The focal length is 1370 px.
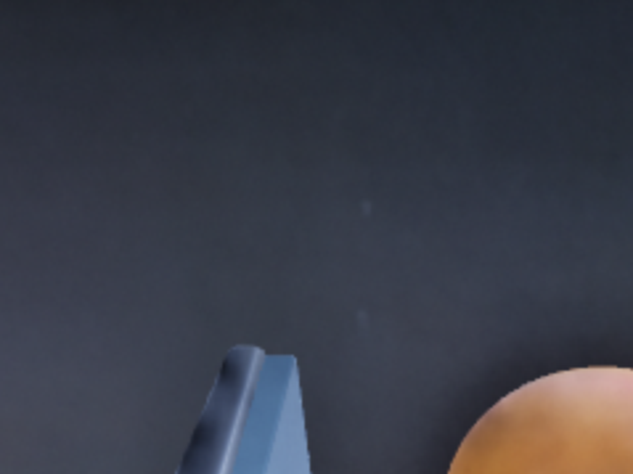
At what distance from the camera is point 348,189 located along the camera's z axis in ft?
0.698

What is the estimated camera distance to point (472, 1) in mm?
213

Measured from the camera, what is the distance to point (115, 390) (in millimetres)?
215

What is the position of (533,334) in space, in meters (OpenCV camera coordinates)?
(0.033, 0.015, 0.206)

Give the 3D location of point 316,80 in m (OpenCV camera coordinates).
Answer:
(0.000, -0.024, 0.216)

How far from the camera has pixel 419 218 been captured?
211 mm

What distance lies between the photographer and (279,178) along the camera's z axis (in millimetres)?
215

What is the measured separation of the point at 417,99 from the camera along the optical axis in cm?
21.3

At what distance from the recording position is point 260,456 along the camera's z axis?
12.7 centimetres

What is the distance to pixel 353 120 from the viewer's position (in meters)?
0.214

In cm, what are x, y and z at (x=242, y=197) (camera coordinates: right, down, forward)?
(-1.1, -0.6, 21.5)

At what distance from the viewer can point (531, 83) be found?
0.210 m
